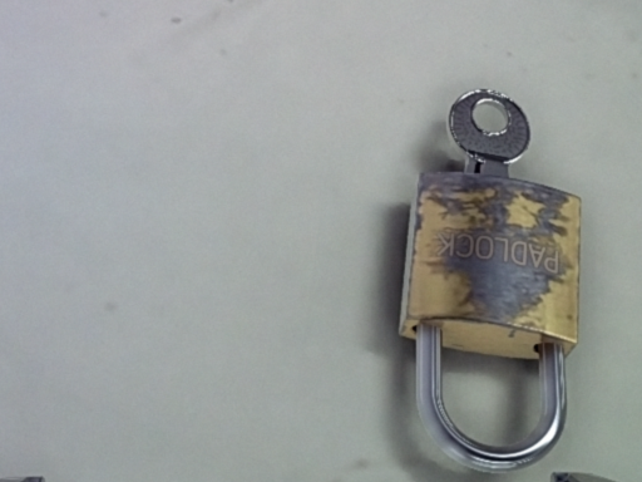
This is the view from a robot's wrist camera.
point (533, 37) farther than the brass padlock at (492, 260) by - 34 mm
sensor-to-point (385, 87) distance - 186 mm
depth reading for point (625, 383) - 169 mm
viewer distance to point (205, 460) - 154 mm
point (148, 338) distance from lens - 160 mm
